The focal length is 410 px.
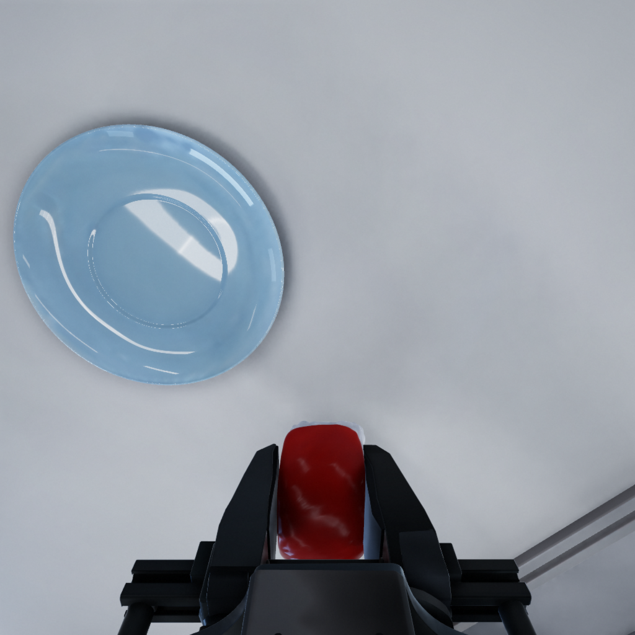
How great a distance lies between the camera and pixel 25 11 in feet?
0.41

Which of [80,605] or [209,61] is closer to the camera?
[209,61]

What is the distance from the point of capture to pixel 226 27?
0.414ft

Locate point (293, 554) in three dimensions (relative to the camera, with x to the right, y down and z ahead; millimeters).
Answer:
(-8, 78, 134)

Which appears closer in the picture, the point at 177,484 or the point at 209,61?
the point at 209,61

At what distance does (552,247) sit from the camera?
153mm

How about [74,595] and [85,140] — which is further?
[74,595]

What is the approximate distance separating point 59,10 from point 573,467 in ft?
0.88

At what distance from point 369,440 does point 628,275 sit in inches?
4.85

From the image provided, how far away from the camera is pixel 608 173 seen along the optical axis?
144 millimetres

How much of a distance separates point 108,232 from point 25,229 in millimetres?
26

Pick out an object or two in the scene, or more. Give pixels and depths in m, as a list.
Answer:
- blue plate [173,219]: 0.145 m

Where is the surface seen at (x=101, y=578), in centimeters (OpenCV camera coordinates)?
(-11.5, 13.9, 21.7)

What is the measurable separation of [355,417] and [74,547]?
0.16 m

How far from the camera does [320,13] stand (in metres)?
0.12

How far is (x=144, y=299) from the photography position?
15.6 cm

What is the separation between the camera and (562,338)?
0.17m

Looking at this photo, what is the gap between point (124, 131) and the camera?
0.423ft
